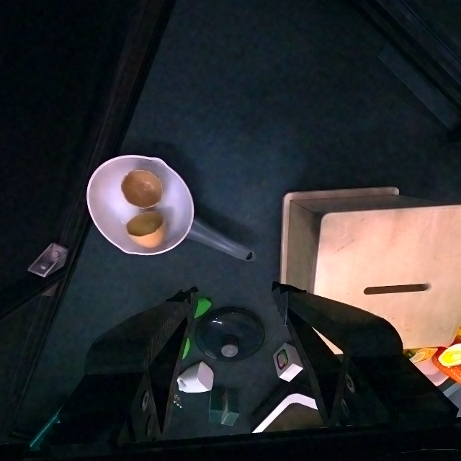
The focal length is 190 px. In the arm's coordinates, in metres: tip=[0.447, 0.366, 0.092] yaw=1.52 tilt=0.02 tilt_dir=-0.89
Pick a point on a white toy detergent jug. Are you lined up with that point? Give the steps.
White toy detergent jug: pixel (199, 382)
Where the gripper would land: (230, 242)
Error right in the picture: about -0.056 m
Error up in the picture: about -0.245 m
Picture right, in the arm's axes = (cos(yaw), sin(yaw)) = (cos(1.52), sin(1.52)) = (0.051, 0.999)
Picture up, in the arm's axes = (-sin(yaw), cos(yaw)) = (-0.999, 0.051)
Move = error right * picture right + error up * picture up = -0.056 * (0.051, 0.999) + (-0.245) * (-0.999, 0.051) = (0.242, -0.068) m
Target = tip + move = (0.447, 0.366) + (0.242, -0.068) = (0.689, 0.298) m
Length of the move = sqrt(0.242^2 + (-0.068)^2) = 0.251 m
Lined up (within 0.02 m)? 0.251 >= 0.02, so no
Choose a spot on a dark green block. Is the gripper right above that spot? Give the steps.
Dark green block: pixel (213, 419)
Where the gripper would land: (230, 242)
Error right in the picture: about -0.037 m
Error up in the picture: about -0.333 m
Picture right, in the arm's axes = (cos(yaw), sin(yaw)) = (cos(1.52), sin(1.52)) = (0.051, 0.999)
Picture up, in the arm's axes = (-sin(yaw), cos(yaw)) = (-0.999, 0.051)
Move = error right * picture right + error up * picture up = -0.037 * (0.051, 0.999) + (-0.333) * (-0.999, 0.051) = (0.331, -0.054) m
Target = tip + move = (0.447, 0.366) + (0.331, -0.054) = (0.778, 0.312) m
Length of the move = sqrt(0.331^2 + (-0.054)^2) = 0.335 m
Lined up (within 0.02 m)? 0.335 >= 0.02, so no
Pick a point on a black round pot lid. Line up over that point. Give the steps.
Black round pot lid: pixel (224, 339)
Where the gripper would land: (230, 242)
Error right in the picture: about -0.013 m
Error up in the picture: about -0.173 m
Picture right, in the arm's axes = (cos(yaw), sin(yaw)) = (cos(1.52), sin(1.52)) = (0.051, 0.999)
Picture up, in the arm's axes = (-sin(yaw), cos(yaw)) = (-0.999, 0.051)
Move = error right * picture right + error up * picture up = -0.013 * (0.051, 0.999) + (-0.173) * (-0.999, 0.051) = (0.172, -0.022) m
Target = tip + move = (0.447, 0.366) + (0.172, -0.022) = (0.619, 0.344) m
Length of the move = sqrt(0.172^2 + (-0.022)^2) = 0.173 m
Lined up before the move (within 0.02 m)? 0.173 >= 0.02, so no
